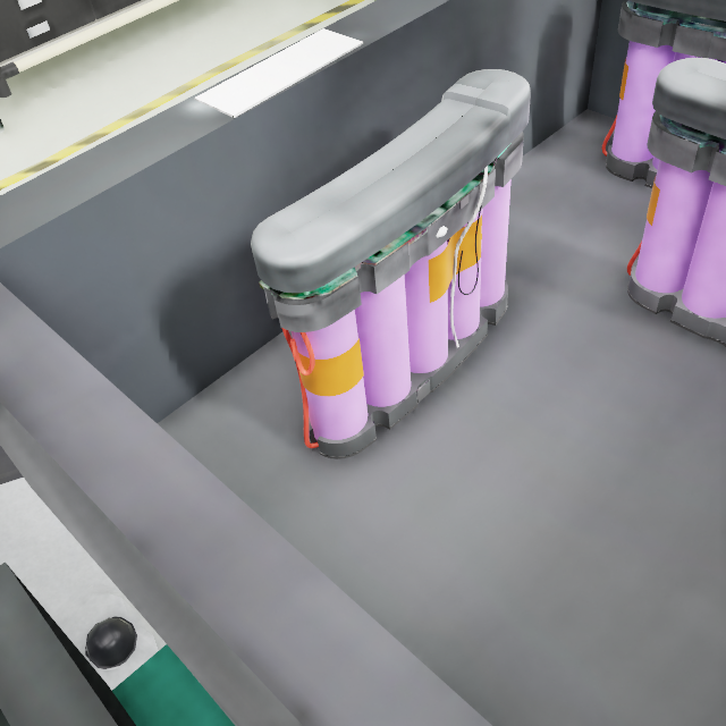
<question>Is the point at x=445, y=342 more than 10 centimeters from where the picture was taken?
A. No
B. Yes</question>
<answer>B</answer>
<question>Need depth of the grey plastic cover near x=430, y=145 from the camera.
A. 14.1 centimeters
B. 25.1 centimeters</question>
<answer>B</answer>
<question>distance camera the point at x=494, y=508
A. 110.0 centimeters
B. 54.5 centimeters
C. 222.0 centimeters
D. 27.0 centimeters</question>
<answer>D</answer>
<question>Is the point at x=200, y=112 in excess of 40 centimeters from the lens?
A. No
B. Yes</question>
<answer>A</answer>
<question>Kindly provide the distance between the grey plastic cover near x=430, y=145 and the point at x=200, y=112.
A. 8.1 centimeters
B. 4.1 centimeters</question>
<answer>A</answer>
